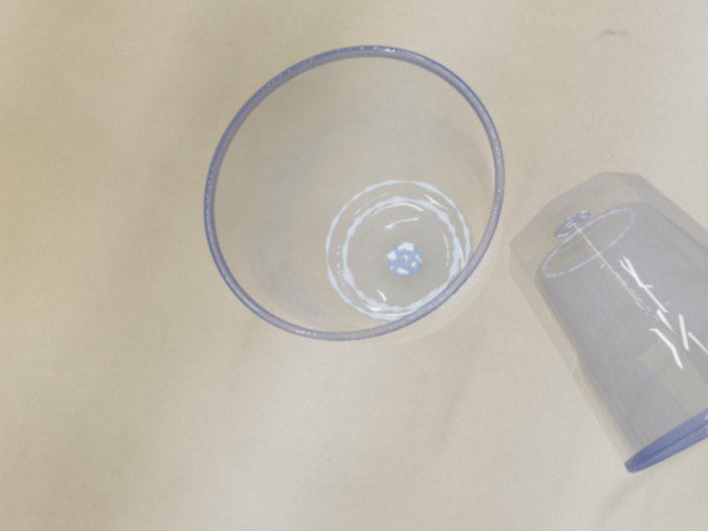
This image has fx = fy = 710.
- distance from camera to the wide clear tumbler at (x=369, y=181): 26.6 centimetres
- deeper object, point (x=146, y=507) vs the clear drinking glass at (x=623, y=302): Point (x=146, y=507)
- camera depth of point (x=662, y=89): 26.6 centimetres
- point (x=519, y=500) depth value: 24.7 centimetres
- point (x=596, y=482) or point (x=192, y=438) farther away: Point (x=192, y=438)
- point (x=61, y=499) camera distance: 29.1 centimetres
